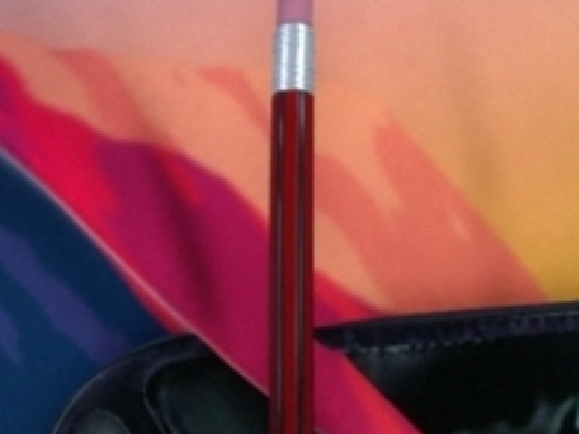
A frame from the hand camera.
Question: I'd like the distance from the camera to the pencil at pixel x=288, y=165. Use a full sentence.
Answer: The pencil at pixel x=288, y=165 appears at a camera distance of 0.090 m.

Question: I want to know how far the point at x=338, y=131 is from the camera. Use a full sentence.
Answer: The z-distance from the camera to the point at x=338, y=131 is 0.139 m.

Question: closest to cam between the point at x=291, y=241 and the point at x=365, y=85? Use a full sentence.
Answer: Of the point at x=365, y=85 and the point at x=291, y=241, the one nearer the lens is the point at x=291, y=241.

